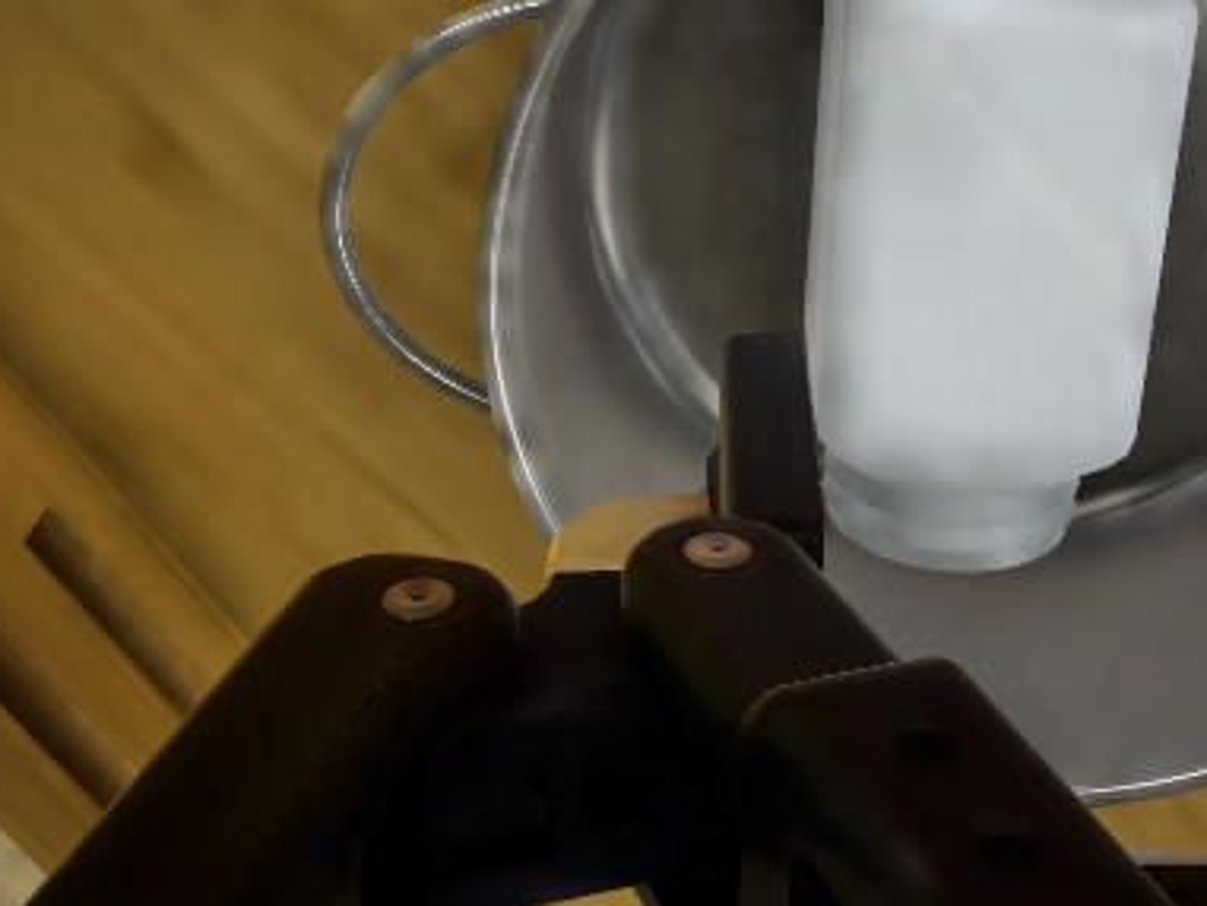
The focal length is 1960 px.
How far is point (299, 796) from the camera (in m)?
0.10
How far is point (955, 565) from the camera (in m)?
0.23
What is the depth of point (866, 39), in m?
0.20
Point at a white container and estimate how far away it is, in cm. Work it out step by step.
Position in the image: (1009, 286)
Edge pixels: (808, 268), (1155, 291)
Size in the image = sqrt((1155 - 808)^2 + (291 - 268)^2) = 348 px
Actual size: about 4.0 cm
Depth = focal length * actual size / size in the image = 1960 * 4.0 / 348 = 22.5 cm
